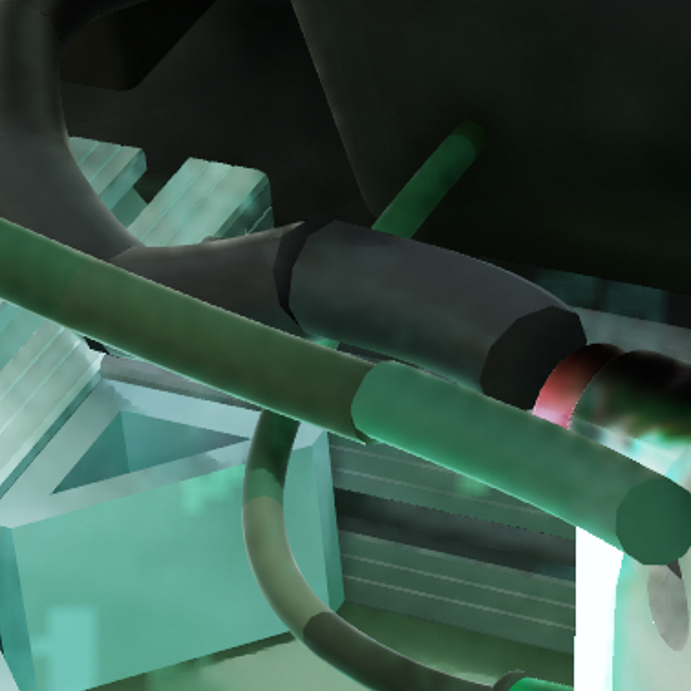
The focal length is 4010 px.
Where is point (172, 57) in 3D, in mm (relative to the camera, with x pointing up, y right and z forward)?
(54, -32, 746)

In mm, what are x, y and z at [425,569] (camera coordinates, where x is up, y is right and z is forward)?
(-34, 12, 607)

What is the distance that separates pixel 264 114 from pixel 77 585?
156mm

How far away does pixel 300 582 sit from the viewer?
1.751 ft

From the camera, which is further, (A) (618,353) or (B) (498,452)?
(A) (618,353)

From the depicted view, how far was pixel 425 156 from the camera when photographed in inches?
26.34

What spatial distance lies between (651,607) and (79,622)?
0.209 meters

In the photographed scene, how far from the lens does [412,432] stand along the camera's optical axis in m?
0.412

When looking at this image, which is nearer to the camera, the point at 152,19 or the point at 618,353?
the point at 618,353

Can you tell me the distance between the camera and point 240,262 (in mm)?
563

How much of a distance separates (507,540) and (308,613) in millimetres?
90

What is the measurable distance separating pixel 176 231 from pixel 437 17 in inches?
2.13

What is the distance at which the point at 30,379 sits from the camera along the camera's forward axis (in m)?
0.613

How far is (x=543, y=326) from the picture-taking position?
1.758 feet

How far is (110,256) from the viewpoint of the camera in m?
0.588

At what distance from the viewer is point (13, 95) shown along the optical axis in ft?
2.047

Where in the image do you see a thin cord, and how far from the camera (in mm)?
(393, 684), 505 mm
